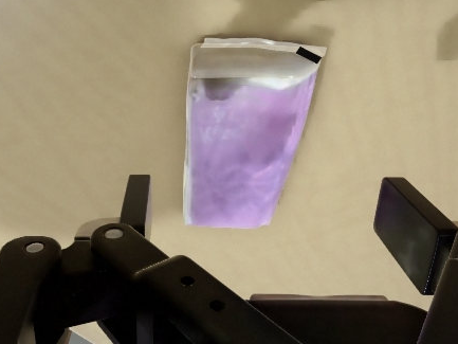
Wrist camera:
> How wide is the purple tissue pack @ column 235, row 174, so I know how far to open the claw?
5.6 cm.
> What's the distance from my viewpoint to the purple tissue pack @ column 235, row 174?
23.0 cm.
